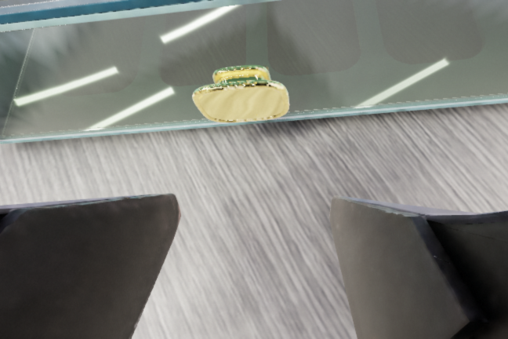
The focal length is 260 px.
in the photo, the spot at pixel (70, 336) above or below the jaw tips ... below
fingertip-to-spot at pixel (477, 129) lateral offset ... 12 cm right
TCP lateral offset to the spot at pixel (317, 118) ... 3 cm right
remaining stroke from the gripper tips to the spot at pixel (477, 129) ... 6 cm
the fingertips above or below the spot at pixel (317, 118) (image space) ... below
